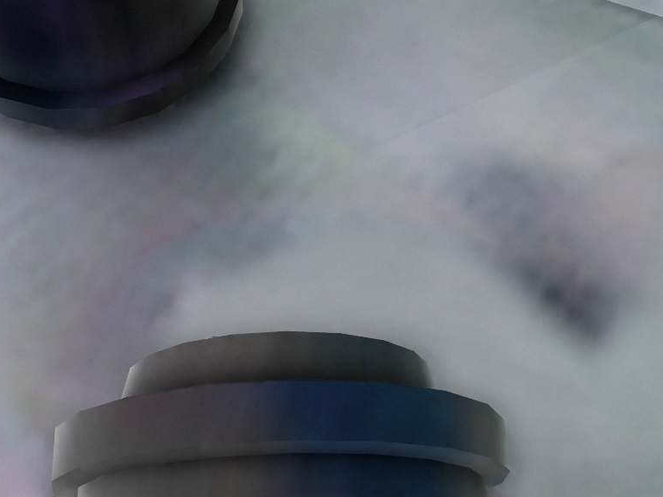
Q: Depth reading at the surface at (556, 192)?
(a) 239 mm
(b) 136 mm
(c) 78 mm
A: (b)
Q: Depth reading at the surface at (34, 405)?
(a) 62 mm
(b) 225 mm
(c) 118 mm
A: (c)
Q: Depth reading at the surface at (23, 282)?
(a) 78 mm
(b) 125 mm
A: (b)
Q: Depth reading at the surface at (15, 247)?
(a) 127 mm
(b) 60 mm
A: (a)
Q: Depth reading at the surface at (175, 369)?
(a) 47 mm
(b) 85 mm
A: (b)
